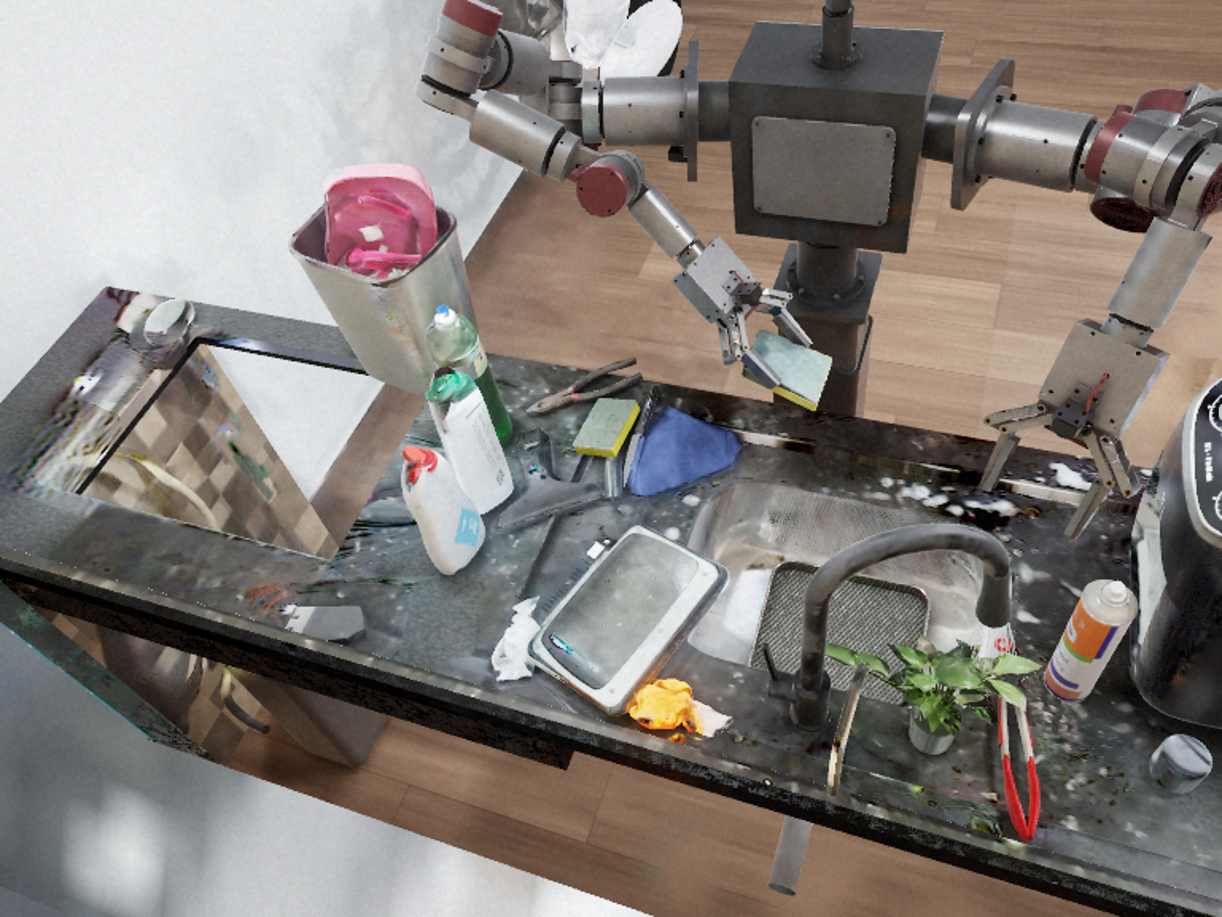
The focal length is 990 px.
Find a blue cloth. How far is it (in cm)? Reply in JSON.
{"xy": [675, 441], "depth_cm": 155.2}
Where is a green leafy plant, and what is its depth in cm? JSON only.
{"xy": [942, 707], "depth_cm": 118.6}
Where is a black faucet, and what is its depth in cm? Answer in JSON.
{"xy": [804, 712], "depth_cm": 123.8}
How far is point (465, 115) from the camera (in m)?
1.27
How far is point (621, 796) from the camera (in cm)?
216.8
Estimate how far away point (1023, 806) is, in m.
1.18
